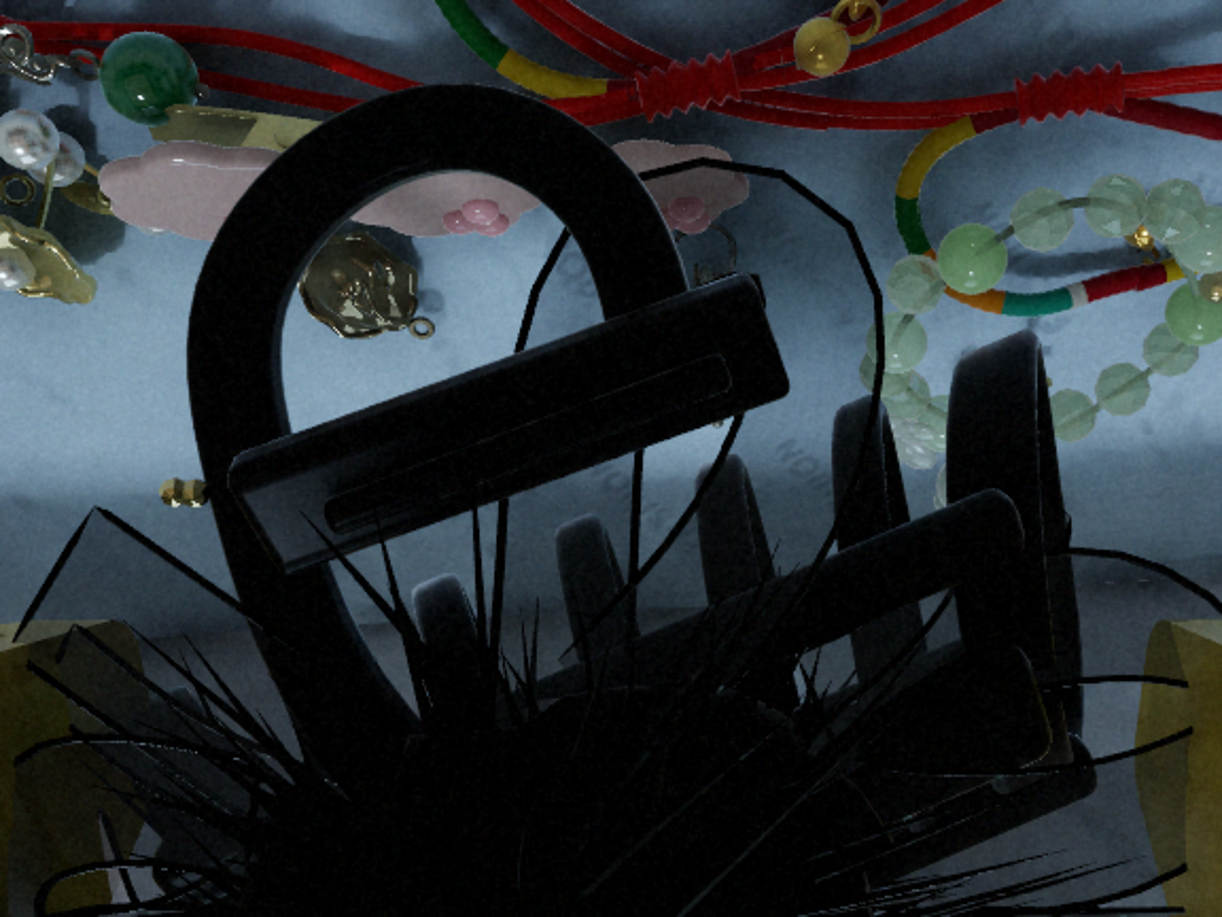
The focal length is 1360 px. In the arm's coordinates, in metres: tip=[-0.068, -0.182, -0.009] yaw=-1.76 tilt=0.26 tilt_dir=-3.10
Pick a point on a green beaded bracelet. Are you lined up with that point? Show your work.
Green beaded bracelet: at (921, 283)
Spot straight below the gripper: (651, 222)
Gap right in the image: about 0.032 m
Gap up in the image: about -0.007 m
Image right, in the arm's axes = (cos(yaw), sin(yaw)) = (cos(-1.76), sin(-1.76)) = (-0.188, -0.982)
Image up, in the arm's axes = (-sin(yaw), cos(yaw)) = (0.982, -0.188)
Move = gap right * image right + gap up * image up = 0.032 * (-0.188, -0.982) + (-0.007) * (0.982, -0.188) = (-0.013, -0.030) m
Goal = tip + move = (-0.068, -0.182) + (-0.013, -0.030) = (-0.081, -0.212) m
Distance to move = sqrt((-0.013)^2 + (-0.030)^2) = 0.033 m
Lined up (within 0.02 m)? 0.033 >= 0.02, so no
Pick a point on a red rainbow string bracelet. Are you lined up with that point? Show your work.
Red rainbow string bracelet: at (830, 35)
Spot straight below the gripper: (651, 222)
Gap right in the image: about 0.020 m
Gap up in the image: about 0.023 m
Image right, in the arm's axes = (cos(yaw), sin(yaw)) = (cos(-1.76), sin(-1.76)) = (-0.188, -0.982)
Image up, in the arm's axes = (-sin(yaw), cos(yaw)) = (0.982, -0.188)
Move = gap right * image right + gap up * image up = 0.020 * (-0.188, -0.982) + 0.023 * (0.982, -0.188) = (0.019, -0.024) m
Goal = tip + move = (-0.068, -0.182) + (0.019, -0.024) = (-0.049, -0.206) m
Distance to move = sqrt(0.019^2 + (-0.024)^2) = 0.031 m
Lined up (within 0.02 m)? 0.031 >= 0.02, so no
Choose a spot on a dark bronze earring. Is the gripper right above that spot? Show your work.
Dark bronze earring: at (342, 298)
Spot straight below the gripper: (651, 222)
Gap right in the image: about -0.039 m
Gap up in the image: about -0.011 m
Image right, in the arm's axes = (cos(yaw), sin(yaw)) = (cos(-1.76), sin(-1.76)) = (-0.188, -0.982)
Image up, in the arm's axes = (-sin(yaw), cos(yaw)) = (0.982, -0.188)
Move = gap right * image right + gap up * image up = -0.039 * (-0.188, -0.982) + (-0.011) * (0.982, -0.188) = (-0.003, 0.040) m
Goal = tip + move = (-0.068, -0.182) + (-0.003, 0.040) = (-0.071, -0.142) m
Distance to move = sqrt((-0.003)^2 + 0.040^2) = 0.040 m
Lined up (within 0.02 m)? 0.040 >= 0.02, so no
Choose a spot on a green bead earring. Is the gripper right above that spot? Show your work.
Green bead earring: at (132, 75)
Spot straight below the gripper: (651, 222)
Gap right in the image: about -0.053 m
Gap up in the image: about 0.021 m
Image right, in the arm's axes = (cos(yaw), sin(yaw)) = (cos(-1.76), sin(-1.76)) = (-0.188, -0.982)
Image up, in the arm's axes = (-sin(yaw), cos(yaw)) = (0.982, -0.188)
Move = gap right * image right + gap up * image up = -0.053 * (-0.188, -0.982) + 0.021 * (0.982, -0.188) = (0.031, 0.048) m
Goal = tip + move = (-0.068, -0.182) + (0.031, 0.048) = (-0.037, -0.134) m
Distance to move = sqrt(0.031^2 + 0.048^2) = 0.057 m
Lined up (within 0.02 m)? 0.057 >= 0.02, so no
